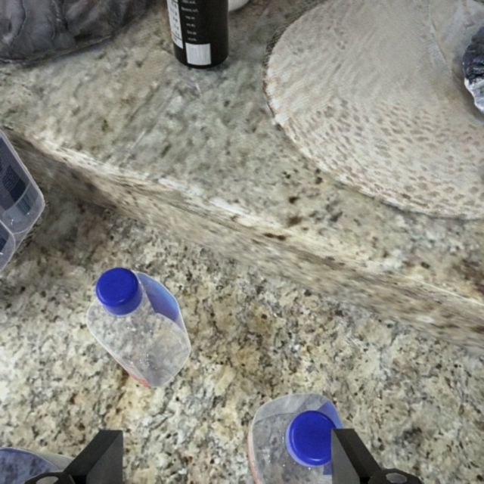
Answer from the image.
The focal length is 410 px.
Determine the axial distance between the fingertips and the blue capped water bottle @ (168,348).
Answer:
The blue capped water bottle @ (168,348): 7.5 inches.
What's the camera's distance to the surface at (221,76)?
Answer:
The camera is 19.0 inches from the surface at (221,76).
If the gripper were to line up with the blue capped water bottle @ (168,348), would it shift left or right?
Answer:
Left!
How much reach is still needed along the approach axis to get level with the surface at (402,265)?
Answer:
The surface at (402,265) is 8.0 inches ahead.
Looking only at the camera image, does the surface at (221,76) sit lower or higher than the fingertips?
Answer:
The surface at (221,76) is higher in the camera image.
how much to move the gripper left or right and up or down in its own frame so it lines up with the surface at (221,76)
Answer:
In the gripper frame, pointing the fingers straight at the surface at (221,76) calls for a shift of 0.8 inches to the left and 11.6 inches up.
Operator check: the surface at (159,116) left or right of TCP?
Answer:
That's left.
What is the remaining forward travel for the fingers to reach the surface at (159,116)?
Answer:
10.9 inches or so.
